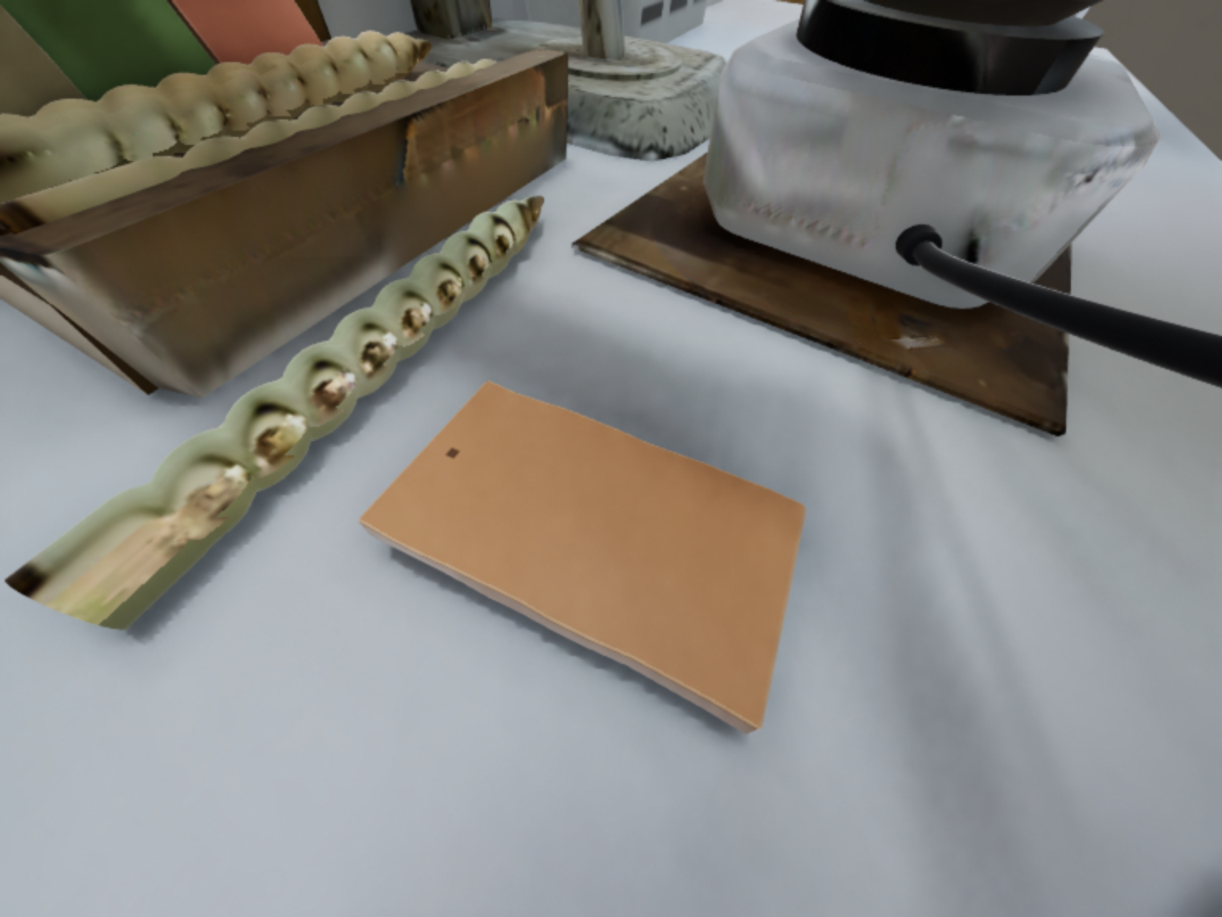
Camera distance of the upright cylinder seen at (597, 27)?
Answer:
around 27.7 centimetres
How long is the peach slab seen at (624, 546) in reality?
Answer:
around 9.0 centimetres
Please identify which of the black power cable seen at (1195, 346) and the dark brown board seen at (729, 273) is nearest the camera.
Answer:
the black power cable
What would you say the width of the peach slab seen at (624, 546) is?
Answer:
around 4.9 centimetres
